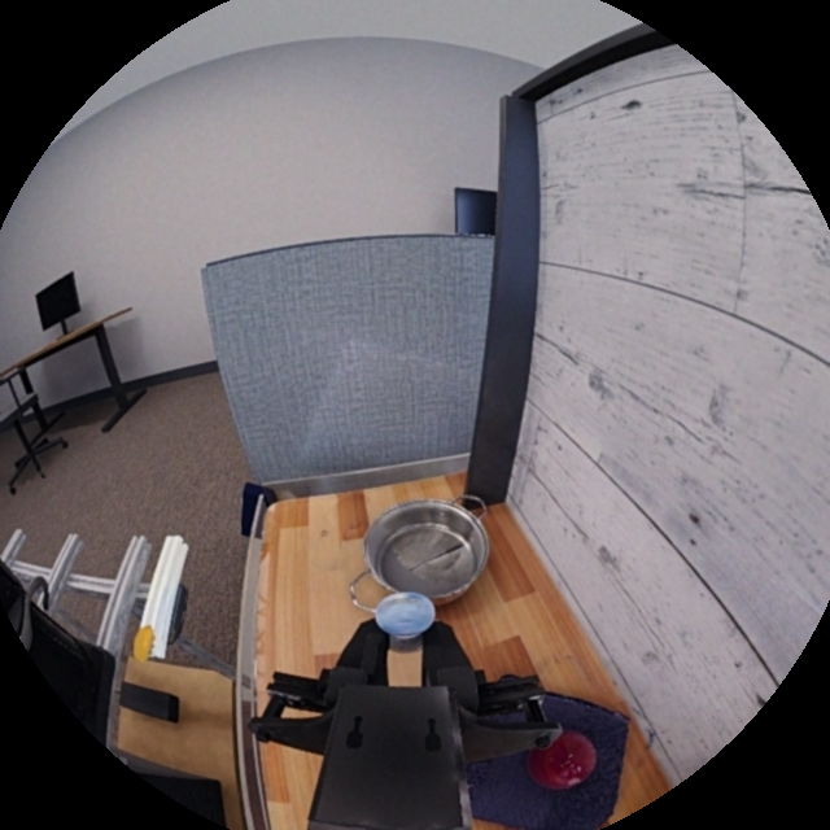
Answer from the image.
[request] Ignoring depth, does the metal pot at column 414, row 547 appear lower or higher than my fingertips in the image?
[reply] higher
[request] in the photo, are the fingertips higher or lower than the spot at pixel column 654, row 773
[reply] higher
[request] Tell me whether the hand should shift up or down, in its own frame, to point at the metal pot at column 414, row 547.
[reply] down
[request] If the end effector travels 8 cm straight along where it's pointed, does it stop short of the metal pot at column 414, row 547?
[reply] yes
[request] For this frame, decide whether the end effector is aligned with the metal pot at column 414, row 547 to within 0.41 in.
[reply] no
